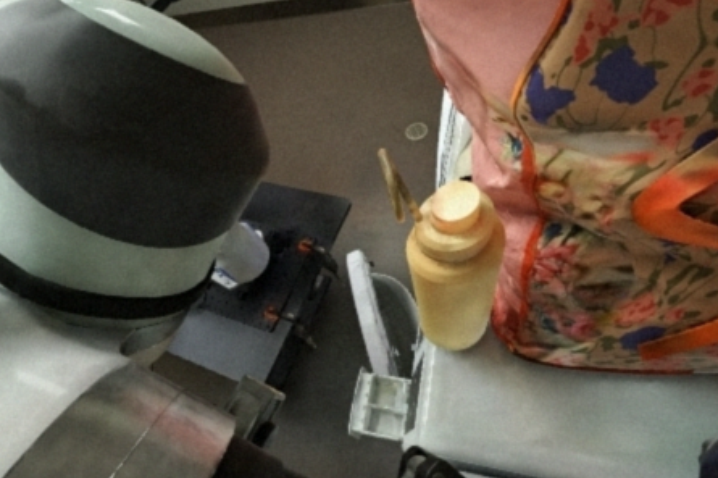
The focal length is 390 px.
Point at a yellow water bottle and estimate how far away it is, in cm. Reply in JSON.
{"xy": [460, 299], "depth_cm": 37.1}
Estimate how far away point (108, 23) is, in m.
0.118
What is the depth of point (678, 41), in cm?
20.7
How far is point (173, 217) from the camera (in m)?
0.139
